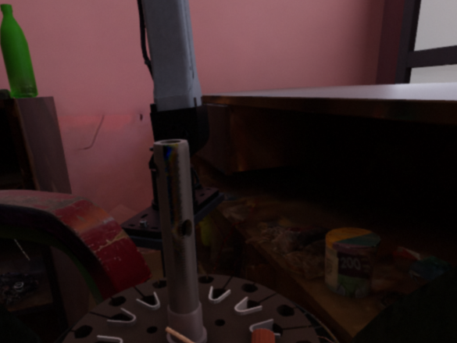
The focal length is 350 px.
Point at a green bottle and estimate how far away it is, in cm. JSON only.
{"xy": [21, 54], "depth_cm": 99.6}
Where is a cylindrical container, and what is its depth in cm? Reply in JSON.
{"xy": [358, 279], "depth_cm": 58.3}
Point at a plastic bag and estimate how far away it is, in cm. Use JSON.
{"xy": [311, 256], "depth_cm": 68.8}
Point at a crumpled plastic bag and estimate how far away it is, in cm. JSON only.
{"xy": [290, 239], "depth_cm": 73.0}
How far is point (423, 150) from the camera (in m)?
0.870
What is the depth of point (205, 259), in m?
1.557
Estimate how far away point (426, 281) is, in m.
0.612
